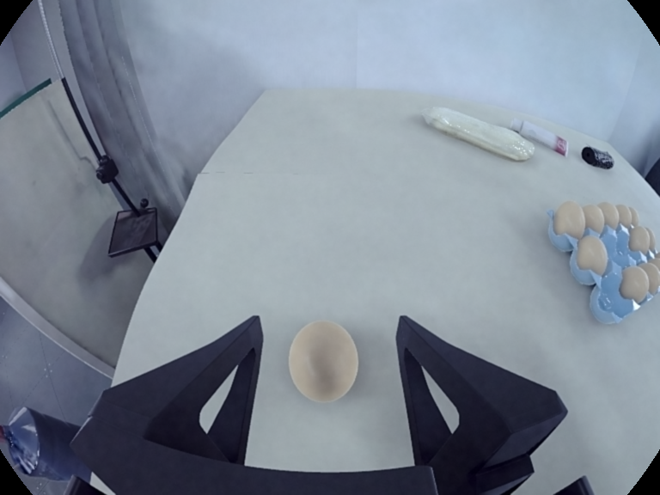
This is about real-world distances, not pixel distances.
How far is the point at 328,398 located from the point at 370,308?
3.16 inches

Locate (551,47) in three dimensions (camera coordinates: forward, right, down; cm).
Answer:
(39.6, 60.4, -54.5)

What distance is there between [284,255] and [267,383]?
10.9cm

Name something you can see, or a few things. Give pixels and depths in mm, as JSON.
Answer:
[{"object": "brown egg", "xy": [322, 345], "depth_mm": 134}, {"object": "white container", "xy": [551, 140], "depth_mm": 394}, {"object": "black roll", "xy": [601, 157], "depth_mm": 363}]

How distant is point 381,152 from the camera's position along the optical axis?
1.135 feet

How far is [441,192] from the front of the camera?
0.941 feet

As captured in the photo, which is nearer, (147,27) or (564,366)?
(564,366)

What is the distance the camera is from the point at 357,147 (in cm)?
35.5

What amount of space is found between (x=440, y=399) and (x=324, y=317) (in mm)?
100

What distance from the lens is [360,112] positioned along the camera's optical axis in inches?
17.89

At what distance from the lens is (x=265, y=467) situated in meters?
0.118

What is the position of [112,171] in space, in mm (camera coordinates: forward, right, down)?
(446, -494, -172)

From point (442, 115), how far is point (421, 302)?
13.48 inches

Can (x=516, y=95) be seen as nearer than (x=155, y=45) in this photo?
No

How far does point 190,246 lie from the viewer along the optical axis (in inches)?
9.31

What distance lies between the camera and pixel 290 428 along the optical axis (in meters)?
0.136

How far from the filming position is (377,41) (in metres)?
0.483

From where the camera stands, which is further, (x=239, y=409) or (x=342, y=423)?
(x=342, y=423)
